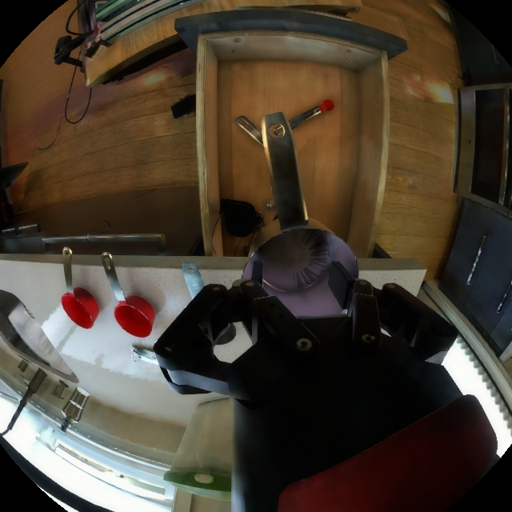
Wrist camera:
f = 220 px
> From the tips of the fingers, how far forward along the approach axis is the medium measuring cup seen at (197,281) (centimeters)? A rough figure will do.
Around 5 centimeters to go.
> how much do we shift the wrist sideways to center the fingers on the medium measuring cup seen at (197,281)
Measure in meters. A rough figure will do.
For the medium measuring cup seen at (197,281): 0.10 meters left.
